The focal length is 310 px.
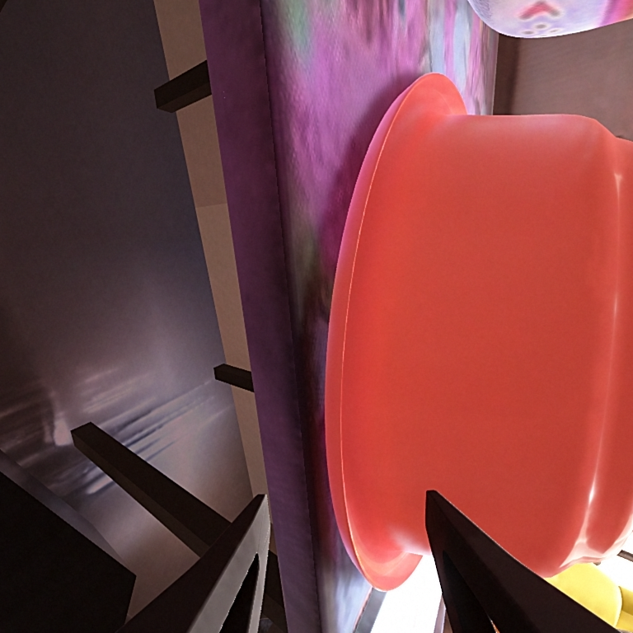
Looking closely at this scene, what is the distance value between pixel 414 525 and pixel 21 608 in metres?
0.653

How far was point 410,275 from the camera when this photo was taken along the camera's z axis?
0.131 m

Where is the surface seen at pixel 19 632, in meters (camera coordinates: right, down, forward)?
(-0.437, 0.465, 0.454)

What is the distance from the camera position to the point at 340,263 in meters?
0.123

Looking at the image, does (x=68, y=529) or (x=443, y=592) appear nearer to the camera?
(x=443, y=592)

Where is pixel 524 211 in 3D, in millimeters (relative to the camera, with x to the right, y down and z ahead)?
(84, -42, 124)

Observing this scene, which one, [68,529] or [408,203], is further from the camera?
[68,529]

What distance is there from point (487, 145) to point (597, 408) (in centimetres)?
12.2

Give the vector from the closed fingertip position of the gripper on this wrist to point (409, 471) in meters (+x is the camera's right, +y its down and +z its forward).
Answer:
(0.032, 0.009, 0.041)

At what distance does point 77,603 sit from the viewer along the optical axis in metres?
0.513

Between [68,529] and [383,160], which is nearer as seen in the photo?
[383,160]

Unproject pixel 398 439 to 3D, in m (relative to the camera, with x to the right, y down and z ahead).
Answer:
(0.036, 0.054, 0.135)

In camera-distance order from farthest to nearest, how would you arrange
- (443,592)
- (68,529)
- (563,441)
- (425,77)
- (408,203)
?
(68,529) > (425,77) > (408,203) > (563,441) > (443,592)

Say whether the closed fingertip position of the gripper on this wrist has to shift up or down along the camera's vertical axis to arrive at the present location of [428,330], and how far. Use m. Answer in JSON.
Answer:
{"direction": "up", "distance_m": 0.055}

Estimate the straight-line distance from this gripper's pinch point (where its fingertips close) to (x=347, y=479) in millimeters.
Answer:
53

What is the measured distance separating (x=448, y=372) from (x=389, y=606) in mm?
222

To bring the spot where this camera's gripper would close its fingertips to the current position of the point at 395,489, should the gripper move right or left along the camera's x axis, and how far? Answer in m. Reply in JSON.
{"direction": "right", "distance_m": 0.028}

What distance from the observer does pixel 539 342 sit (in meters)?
0.113

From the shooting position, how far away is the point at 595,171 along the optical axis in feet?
0.410

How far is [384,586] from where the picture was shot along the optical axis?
0.603ft

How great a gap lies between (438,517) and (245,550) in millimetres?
51

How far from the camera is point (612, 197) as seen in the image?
0.397 feet

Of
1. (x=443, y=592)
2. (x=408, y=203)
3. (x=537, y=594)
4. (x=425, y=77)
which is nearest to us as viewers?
(x=537, y=594)

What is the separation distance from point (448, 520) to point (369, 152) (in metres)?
0.136

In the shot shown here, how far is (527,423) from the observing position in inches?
4.53

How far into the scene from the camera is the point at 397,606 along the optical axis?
0.252m

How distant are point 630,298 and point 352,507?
5.77 inches
